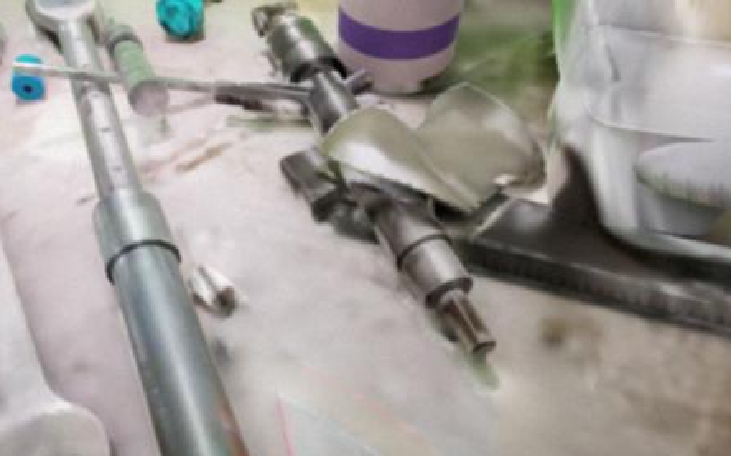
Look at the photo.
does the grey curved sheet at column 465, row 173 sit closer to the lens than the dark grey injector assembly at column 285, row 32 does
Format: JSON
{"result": true}
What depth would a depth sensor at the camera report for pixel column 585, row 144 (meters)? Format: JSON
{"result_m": 0.216}
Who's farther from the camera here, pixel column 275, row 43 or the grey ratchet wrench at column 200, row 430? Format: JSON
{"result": "pixel column 275, row 43"}
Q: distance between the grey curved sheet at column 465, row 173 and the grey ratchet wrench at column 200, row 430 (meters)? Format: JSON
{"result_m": 0.149}
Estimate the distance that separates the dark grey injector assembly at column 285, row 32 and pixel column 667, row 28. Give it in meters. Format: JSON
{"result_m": 0.168}
